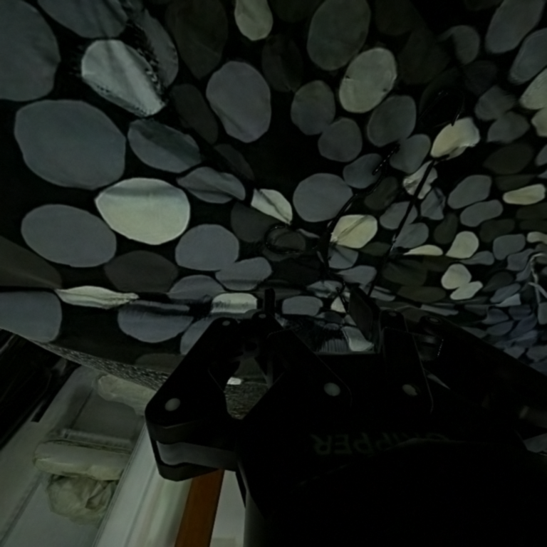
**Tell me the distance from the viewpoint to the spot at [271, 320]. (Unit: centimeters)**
About 11.6 cm

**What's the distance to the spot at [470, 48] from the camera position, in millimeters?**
About 210 mm

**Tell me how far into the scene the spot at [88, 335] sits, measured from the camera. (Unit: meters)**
About 0.372 m

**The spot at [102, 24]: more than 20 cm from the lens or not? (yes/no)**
Yes

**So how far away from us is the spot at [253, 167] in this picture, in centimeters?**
About 32.0 cm

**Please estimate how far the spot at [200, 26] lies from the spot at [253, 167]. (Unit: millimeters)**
About 150 mm

